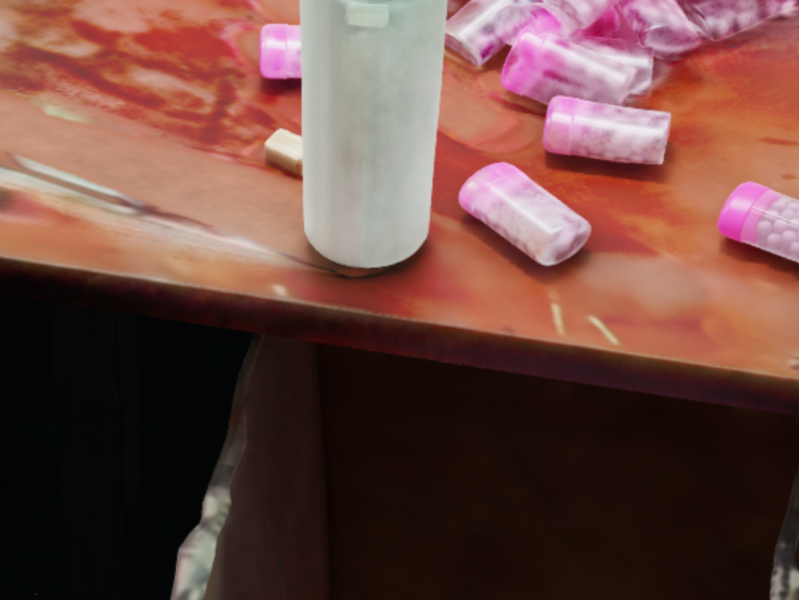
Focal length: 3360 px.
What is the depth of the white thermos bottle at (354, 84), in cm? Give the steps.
Real span ≈ 6.7 cm
Endpoints: (301, 84), (441, 84)
Span in pixels = 441 - 301 = 140 px
Distance = focal length · real span / span in pixels = 3360 · 6.7 / 140 = 160.8 cm
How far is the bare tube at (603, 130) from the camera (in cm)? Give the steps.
Real span ≈ 6.3 cm
Endpoints: (545, 122), (666, 140)
Span in pixels = √((666 - 545)² + (140 - 122)²) = 122 px
Distance = focal length · real span / span in pixels = 3360 · 6.3 / 122 = 173.5 cm
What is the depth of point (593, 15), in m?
1.766
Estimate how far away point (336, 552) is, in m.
1.982
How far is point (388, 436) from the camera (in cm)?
191.6
